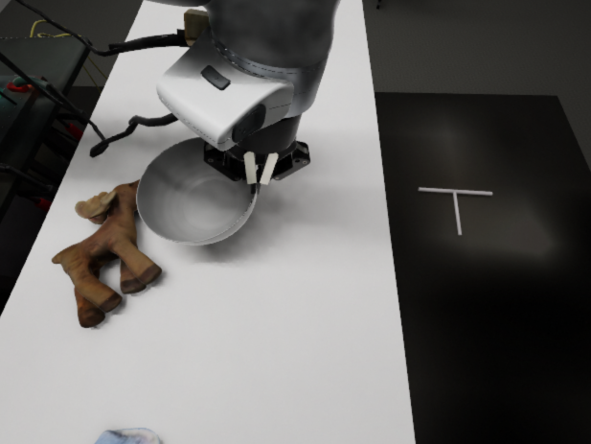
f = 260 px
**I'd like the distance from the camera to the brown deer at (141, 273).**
Measured from the camera, the brown deer at (141, 273) is 37.8 cm away.

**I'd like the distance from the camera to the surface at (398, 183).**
Measured from the camera, the surface at (398, 183) is 155.5 cm away.

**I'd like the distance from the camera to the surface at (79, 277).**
Measured from the camera, the surface at (79, 277) is 36.1 cm away.

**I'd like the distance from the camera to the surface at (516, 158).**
Measured from the camera, the surface at (516, 158) is 158.9 cm away.

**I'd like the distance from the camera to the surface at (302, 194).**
Measured from the camera, the surface at (302, 194) is 45.1 cm away.

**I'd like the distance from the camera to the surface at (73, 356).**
Measured from the camera, the surface at (73, 356) is 36.8 cm away.

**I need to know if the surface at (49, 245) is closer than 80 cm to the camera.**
Yes.

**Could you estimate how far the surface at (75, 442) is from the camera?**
In this image, the depth of the surface at (75, 442) is roughly 33.2 cm.

